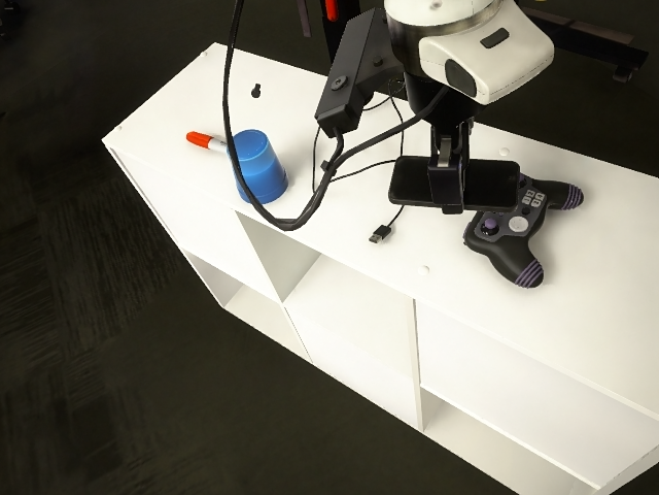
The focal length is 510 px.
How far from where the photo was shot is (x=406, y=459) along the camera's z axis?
1.074 m

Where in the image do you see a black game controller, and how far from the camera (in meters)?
(516, 261), 0.563 meters

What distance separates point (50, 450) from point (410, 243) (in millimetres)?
1072

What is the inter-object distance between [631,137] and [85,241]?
5.427 feet

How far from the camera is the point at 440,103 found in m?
0.429

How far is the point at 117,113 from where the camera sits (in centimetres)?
193.9

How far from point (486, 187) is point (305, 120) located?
14.47 inches

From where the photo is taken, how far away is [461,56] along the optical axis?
1.190 feet

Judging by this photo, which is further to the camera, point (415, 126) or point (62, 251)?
point (62, 251)

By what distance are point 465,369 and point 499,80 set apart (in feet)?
1.447

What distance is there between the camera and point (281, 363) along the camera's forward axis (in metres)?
1.245

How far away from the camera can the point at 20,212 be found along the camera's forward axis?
1712 millimetres

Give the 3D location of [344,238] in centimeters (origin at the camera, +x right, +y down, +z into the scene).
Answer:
(2.0, -1.1, 66.7)

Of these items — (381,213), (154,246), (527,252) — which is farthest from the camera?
(154,246)

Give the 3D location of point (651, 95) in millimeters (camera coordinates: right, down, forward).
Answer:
(973, -459, 1544)

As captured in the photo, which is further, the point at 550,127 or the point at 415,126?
the point at 550,127

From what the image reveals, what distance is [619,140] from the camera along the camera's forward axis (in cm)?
146.4

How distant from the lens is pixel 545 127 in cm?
154.0
